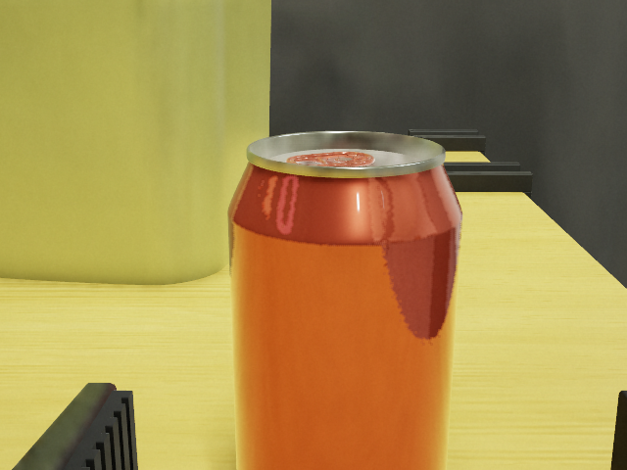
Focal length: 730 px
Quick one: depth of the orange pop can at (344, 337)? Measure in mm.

179mm

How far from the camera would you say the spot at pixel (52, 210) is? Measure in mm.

405mm

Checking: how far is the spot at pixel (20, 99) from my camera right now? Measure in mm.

386mm

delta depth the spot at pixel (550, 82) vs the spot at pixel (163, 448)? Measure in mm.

1110mm

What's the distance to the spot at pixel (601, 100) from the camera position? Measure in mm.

1419mm

